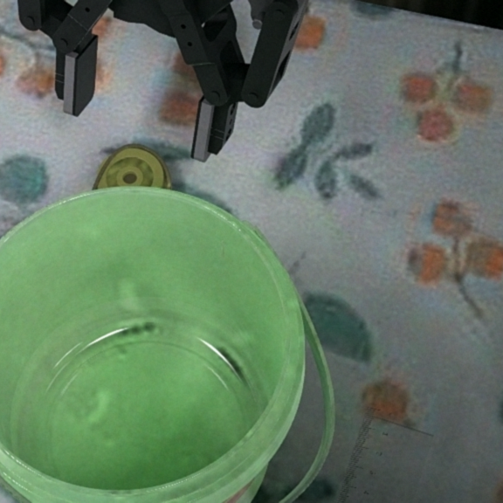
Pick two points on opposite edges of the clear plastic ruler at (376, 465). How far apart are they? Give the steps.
True size ~ 3.3 cm
Endpoints: (350, 457), (419, 480)
Size in the image = sqrt((419 - 350)**2 + (480 - 457)**2) = 73 px
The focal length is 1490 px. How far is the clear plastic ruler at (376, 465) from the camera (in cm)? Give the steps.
Depth = focal length * true size / size in the image = 1490 * 3.3 / 73 = 67.4 cm
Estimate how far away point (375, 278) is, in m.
0.733
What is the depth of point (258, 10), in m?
0.649
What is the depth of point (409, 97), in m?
0.777
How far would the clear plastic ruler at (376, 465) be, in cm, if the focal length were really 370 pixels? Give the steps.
Depth = focal length * true size / size in the image = 370 * 3.3 / 73 = 16.7 cm
